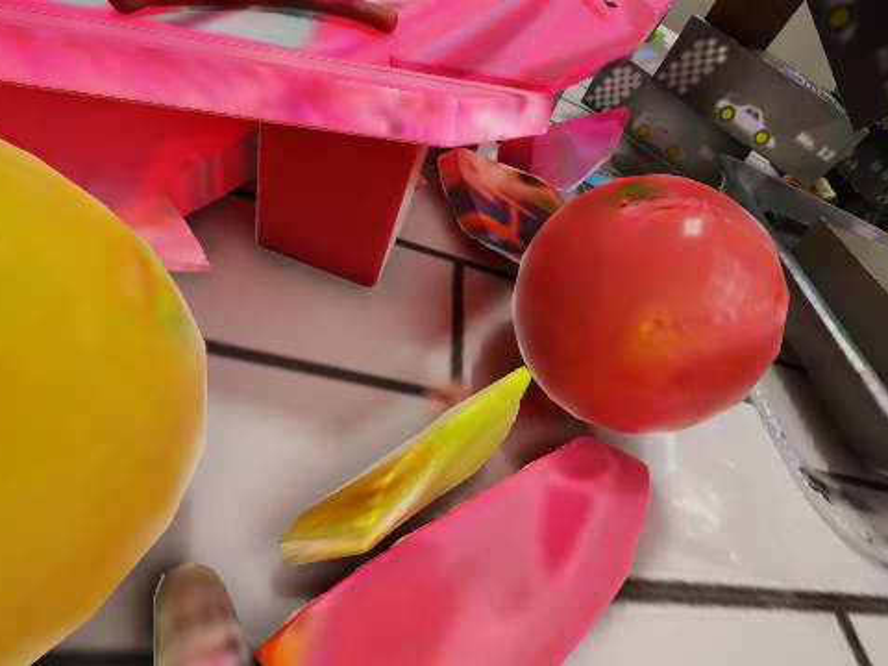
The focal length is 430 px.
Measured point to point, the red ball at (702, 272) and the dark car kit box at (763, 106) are 260 millimeters apart.
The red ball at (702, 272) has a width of 58 millimeters.
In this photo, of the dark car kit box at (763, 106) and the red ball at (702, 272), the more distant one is the dark car kit box.
